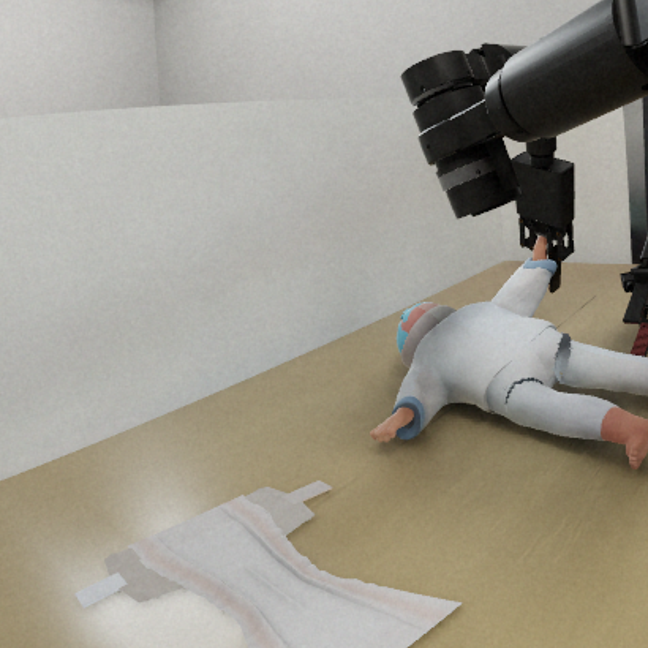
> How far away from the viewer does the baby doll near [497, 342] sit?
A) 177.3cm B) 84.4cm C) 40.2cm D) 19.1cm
B
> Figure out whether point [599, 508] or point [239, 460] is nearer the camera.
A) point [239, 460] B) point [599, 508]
B
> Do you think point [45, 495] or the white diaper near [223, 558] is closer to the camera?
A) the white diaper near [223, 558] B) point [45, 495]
A
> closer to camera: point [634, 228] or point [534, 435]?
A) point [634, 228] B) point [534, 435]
B
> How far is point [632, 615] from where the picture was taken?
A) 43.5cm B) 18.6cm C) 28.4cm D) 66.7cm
A
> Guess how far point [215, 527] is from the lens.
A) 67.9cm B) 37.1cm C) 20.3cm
A
